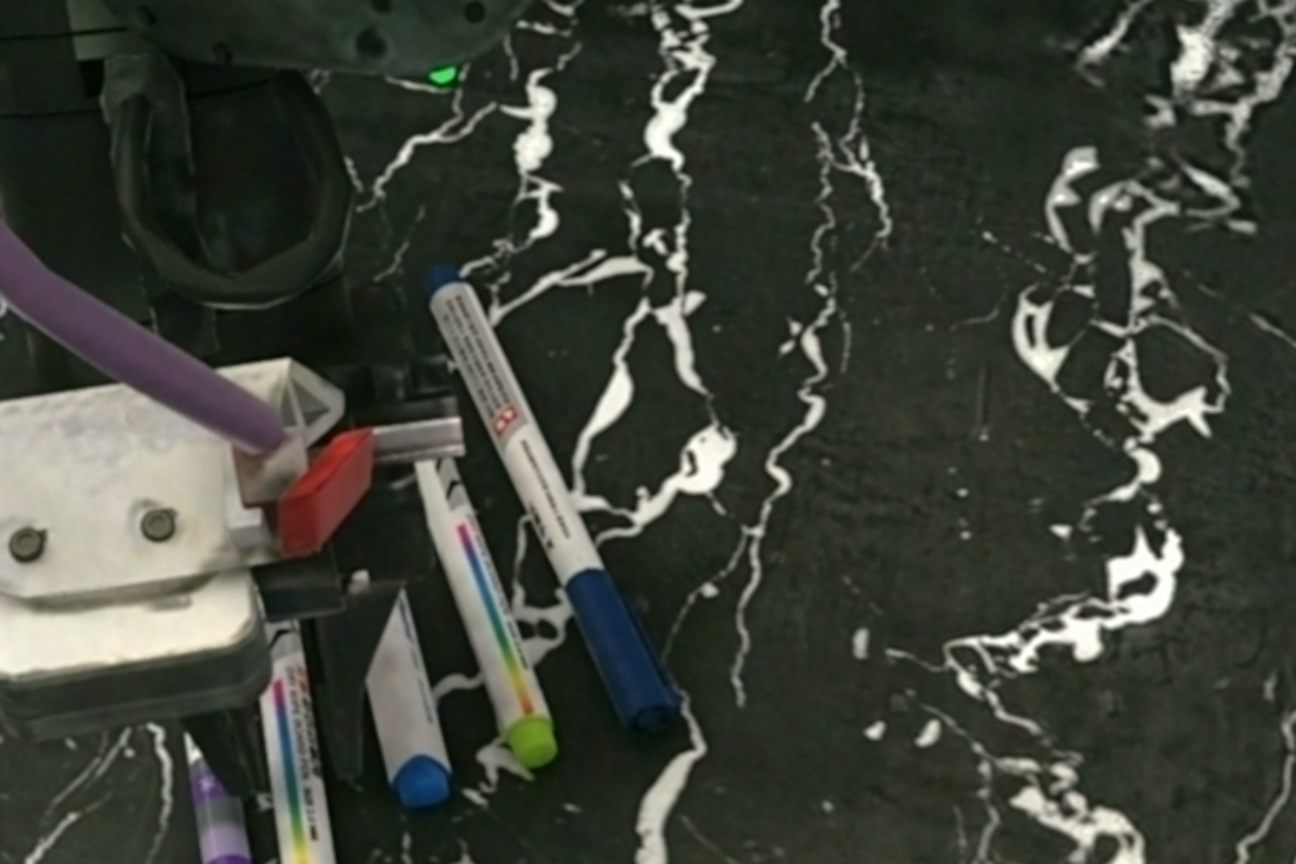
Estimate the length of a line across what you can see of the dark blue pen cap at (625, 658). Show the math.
Real size ≈ 4.1 cm
Edge pixels: (583, 569), (659, 728)
Size in the image = √((659 - 583)² + (728 - 569)²) = 176 px
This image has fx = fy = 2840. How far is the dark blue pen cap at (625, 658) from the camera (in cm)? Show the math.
Distance = focal length · real size / size in the image = 2840 · 4.1 / 176 = 66.2 cm
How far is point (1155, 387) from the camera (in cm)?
68.4
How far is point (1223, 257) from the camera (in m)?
0.706
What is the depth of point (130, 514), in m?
0.423
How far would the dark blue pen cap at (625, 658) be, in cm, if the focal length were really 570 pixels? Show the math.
Distance = focal length · real size / size in the image = 570 · 4.1 / 176 = 13.3 cm
